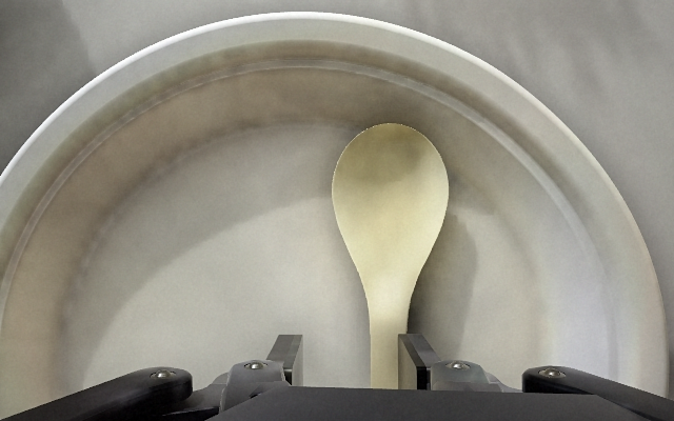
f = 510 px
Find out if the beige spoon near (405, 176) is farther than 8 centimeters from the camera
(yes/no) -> yes
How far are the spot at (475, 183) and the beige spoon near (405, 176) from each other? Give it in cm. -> 2.4 centimeters
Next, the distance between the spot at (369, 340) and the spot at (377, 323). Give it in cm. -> 1.8 centimeters
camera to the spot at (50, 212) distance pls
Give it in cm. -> 16.2 centimeters
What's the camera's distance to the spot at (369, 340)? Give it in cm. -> 17.2 centimeters
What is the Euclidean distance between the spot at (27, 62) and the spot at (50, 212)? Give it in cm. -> 5.7 centimeters
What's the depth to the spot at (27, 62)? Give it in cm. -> 17.8 centimeters
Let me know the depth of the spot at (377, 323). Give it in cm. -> 15.7 centimeters
